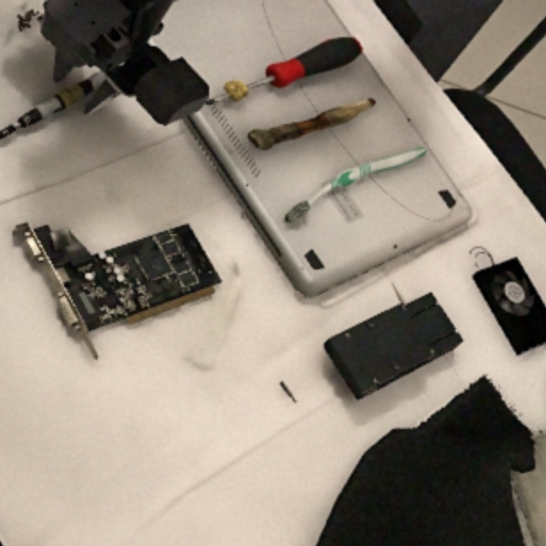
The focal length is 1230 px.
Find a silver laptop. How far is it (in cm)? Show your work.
Position in the image: (412, 201)
Edge pixels: (275, 87), (390, 260)
Size in the image = sqrt((390 - 275)**2 + (260 - 87)**2) = 208 px
Actual size ~ 20.3 cm
Distance from the camera = focal length * actual size / size in the image = 1230 * 20.3 / 208 = 120.0 cm
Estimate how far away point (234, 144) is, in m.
1.140
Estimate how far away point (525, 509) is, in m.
1.127
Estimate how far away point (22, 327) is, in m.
0.993
